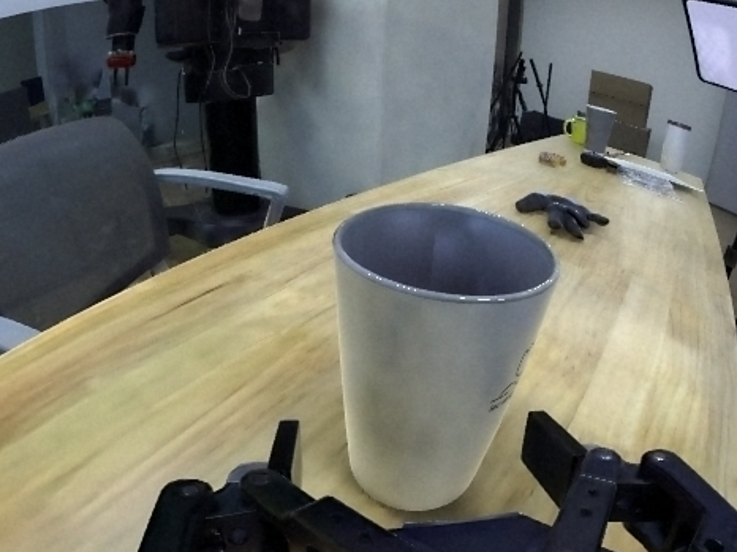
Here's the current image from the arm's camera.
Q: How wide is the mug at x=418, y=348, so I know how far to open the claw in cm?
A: Around 7.2 cm, I'd say.
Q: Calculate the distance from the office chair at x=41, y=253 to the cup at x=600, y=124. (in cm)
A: It comes to 130.6 cm.
